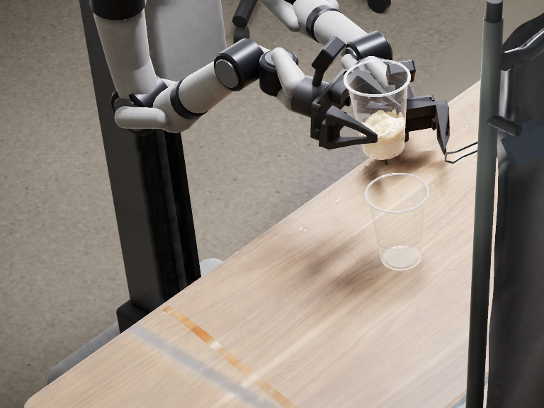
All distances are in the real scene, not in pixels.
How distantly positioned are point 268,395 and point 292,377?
47mm

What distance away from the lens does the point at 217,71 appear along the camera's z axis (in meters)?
3.127

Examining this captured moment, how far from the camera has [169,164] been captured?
12.410 ft

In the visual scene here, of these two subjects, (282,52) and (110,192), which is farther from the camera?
(110,192)

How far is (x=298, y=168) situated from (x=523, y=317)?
2.578 m

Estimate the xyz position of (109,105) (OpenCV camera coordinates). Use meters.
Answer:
(-0.286, -0.173, 3.692)

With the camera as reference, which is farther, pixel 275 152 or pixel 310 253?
pixel 275 152

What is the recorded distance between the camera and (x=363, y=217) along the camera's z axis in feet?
10.550

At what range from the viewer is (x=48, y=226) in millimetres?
4689

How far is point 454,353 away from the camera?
9.694 feet

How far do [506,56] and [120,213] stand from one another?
1.976m

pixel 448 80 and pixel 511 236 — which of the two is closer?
pixel 511 236

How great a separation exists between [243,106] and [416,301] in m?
1.992

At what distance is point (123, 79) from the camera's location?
10.837 feet

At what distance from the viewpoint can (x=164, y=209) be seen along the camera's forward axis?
12.537 ft

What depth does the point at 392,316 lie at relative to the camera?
3.029 meters

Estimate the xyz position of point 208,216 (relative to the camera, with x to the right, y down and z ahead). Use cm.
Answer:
(-14.1, 2.8, 466.6)
